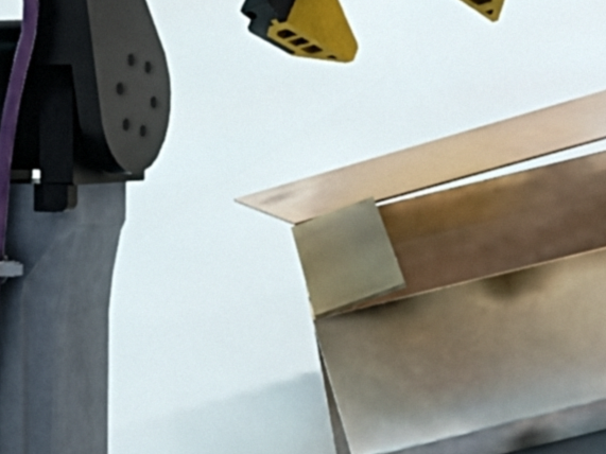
What is the depth value of the cardboard box located at (595, 303)? Round it. Don't use digits. -> ninety-nine centimetres
How much farther from the camera is the point at (515, 348) than the point at (9, 432)? Round it. Don't use digits. -> twenty-five centimetres
Tell me the distance from the camera to the point at (365, 432). Round it. Don't use digits. -> ninety-six centimetres
